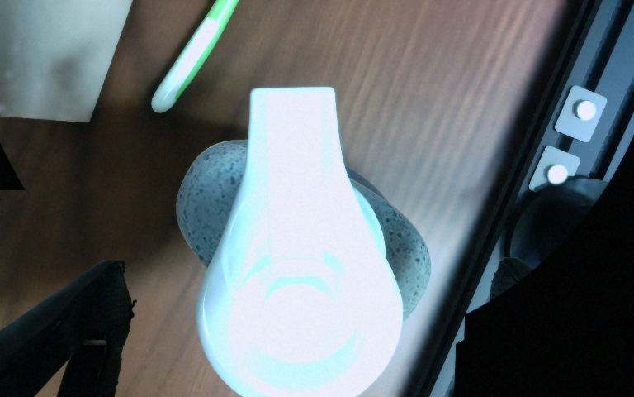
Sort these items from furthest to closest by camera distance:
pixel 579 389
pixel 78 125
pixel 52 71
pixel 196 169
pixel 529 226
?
pixel 78 125, pixel 529 226, pixel 52 71, pixel 196 169, pixel 579 389

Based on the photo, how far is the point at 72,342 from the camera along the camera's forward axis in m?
0.089

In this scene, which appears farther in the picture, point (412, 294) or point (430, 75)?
point (430, 75)

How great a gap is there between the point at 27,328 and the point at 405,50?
20.2 centimetres

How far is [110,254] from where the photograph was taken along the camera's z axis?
0.249 meters

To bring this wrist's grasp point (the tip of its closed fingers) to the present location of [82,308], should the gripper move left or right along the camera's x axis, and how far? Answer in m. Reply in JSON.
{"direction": "left", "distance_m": 0.042}

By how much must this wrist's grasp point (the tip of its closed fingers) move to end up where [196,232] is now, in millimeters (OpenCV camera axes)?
(-33, -9, 31)

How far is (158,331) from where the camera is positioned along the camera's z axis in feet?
0.835

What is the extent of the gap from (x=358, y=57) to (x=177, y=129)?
9.3 centimetres

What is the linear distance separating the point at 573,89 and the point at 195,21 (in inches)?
6.81

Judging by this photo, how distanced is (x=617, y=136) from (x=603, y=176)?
20 millimetres

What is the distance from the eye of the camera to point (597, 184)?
0.721 ft

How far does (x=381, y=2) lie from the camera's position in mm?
236

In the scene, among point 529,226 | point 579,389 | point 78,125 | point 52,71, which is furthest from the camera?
point 78,125

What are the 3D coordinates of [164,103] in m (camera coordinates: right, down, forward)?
(-0.069, -0.043, 0.229)

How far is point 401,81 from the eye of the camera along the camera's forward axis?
24.1 cm

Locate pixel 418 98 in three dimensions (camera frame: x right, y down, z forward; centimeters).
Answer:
(4.9, -4.7, 24.2)

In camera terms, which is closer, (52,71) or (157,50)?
(52,71)

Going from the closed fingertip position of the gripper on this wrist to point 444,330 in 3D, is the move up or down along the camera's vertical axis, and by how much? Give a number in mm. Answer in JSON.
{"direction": "down", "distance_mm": 46}

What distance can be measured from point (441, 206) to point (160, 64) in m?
0.150

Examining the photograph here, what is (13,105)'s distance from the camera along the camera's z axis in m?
0.176

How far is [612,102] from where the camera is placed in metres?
0.224

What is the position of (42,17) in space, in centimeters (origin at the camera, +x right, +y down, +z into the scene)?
(-9.4, -6.1, 17.3)

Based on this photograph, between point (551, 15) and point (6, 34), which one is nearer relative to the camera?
point (6, 34)

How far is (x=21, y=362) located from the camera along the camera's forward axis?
0.246 ft

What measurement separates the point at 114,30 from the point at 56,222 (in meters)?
0.096

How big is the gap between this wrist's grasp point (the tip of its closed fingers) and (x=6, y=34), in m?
0.126
